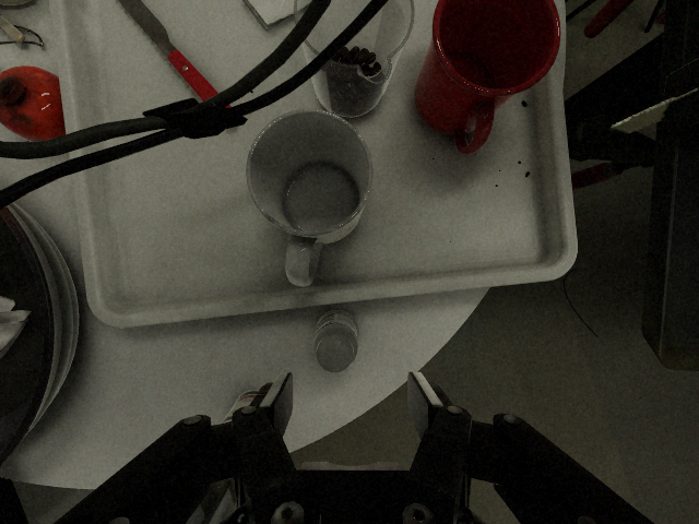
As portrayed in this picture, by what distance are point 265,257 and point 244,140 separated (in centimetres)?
11.6

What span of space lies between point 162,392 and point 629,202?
1.464 meters

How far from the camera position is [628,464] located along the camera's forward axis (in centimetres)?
103.6

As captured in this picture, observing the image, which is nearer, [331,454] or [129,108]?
[129,108]

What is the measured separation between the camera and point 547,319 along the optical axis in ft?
3.355

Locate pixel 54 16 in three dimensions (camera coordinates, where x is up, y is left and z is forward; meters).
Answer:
(0.215, 0.260, 0.245)

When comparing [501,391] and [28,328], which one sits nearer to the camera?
[28,328]

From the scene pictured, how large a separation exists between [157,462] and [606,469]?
156.1 centimetres

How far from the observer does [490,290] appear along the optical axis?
101.7 centimetres

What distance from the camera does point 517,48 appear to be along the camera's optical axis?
23.3 centimetres

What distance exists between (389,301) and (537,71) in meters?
0.218

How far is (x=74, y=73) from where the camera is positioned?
0.820ft

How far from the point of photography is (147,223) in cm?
27.2

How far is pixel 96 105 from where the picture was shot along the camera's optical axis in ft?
0.865

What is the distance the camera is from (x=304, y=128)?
19.7cm

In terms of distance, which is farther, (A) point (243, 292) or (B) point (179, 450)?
(A) point (243, 292)

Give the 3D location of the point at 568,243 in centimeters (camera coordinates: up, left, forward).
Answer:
(1.6, -19.8, 25.3)
